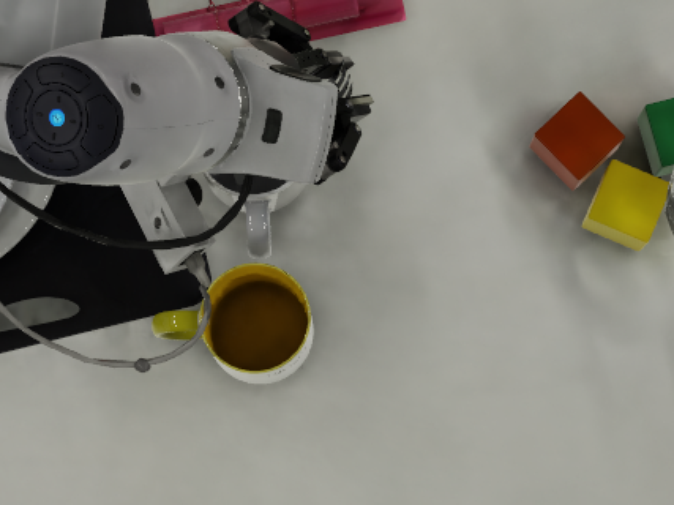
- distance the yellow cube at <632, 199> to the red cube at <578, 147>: 0.2 feet
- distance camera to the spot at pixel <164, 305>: 5.6 feet
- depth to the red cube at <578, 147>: 5.4 feet
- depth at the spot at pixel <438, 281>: 5.6 feet
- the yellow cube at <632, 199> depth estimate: 5.4 feet
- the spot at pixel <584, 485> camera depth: 5.5 feet
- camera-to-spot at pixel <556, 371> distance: 5.5 feet
